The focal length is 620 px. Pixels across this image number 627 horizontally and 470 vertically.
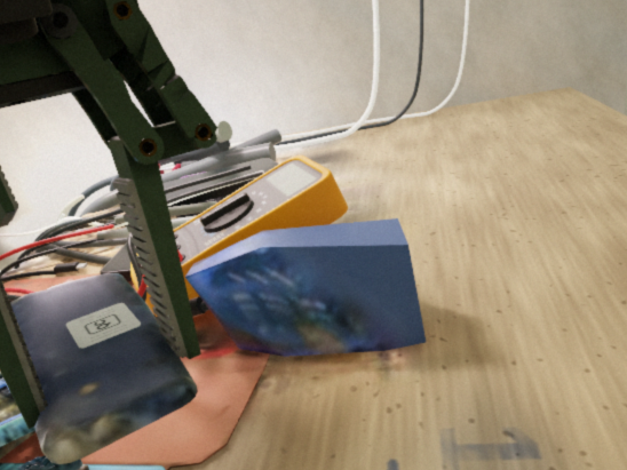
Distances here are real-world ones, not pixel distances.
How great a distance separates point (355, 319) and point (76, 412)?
0.175m

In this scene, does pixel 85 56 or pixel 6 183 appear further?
pixel 6 183

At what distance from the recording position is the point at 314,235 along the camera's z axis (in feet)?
1.188

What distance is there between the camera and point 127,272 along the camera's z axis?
0.474 metres

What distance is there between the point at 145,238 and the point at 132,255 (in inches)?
6.44

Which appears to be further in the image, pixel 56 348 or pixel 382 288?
pixel 382 288

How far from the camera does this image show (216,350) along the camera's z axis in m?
0.365

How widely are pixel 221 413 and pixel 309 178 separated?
0.163 meters

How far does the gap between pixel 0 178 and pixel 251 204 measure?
15.6 cm

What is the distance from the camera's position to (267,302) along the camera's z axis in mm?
349

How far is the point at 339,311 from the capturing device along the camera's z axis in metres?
0.342

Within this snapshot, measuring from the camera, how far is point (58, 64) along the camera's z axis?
0.628 ft

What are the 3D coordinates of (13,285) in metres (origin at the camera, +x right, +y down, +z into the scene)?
(-0.253, 0.042, 0.514)

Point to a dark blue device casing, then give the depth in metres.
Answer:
[65, 333], 0.248 metres

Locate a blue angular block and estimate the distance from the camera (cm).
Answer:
(260, 292), 35.0 cm

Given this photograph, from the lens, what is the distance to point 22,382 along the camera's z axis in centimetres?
19.7

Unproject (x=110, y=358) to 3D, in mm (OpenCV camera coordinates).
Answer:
(-75, 45, 226)

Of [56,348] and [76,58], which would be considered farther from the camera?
[56,348]

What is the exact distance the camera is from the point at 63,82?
0.193 metres
